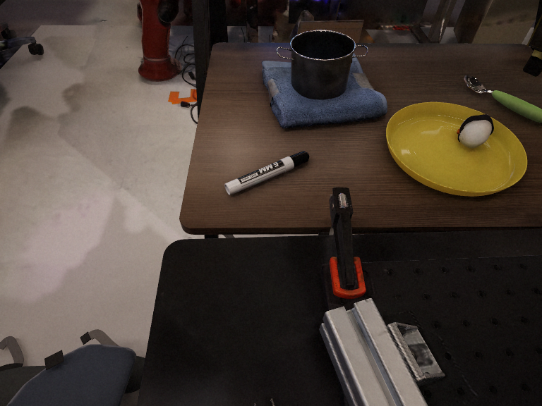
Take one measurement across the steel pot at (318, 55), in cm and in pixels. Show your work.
Real size ≈ 11.1 cm
Edges: (297, 92), (333, 31)
Apparent size = √((333 - 297)² + (92 - 31)²) = 71 px
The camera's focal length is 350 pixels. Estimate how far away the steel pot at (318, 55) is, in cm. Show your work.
Distance = focal length · real size / apparent size = 350 · 11.1 / 71 = 54.7 cm
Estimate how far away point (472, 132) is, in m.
0.472
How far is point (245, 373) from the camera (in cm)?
28.2
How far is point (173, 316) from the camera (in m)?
0.310
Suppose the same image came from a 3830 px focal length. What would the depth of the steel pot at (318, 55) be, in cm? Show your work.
Distance = focal length · real size / apparent size = 3830 · 11.1 / 71 = 598.8 cm
